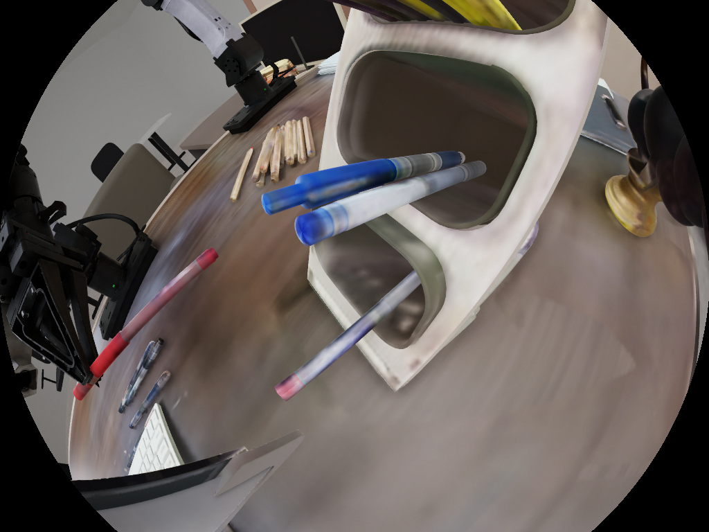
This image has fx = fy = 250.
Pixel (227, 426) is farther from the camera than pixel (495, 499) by 0.074 m.
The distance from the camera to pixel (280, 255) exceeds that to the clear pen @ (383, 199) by 0.152 m.
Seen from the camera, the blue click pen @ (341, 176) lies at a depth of 0.073 m.
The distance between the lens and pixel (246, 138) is 0.388 m.
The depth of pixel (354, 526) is 0.099 m.
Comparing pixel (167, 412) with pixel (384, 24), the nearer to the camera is pixel (384, 24).
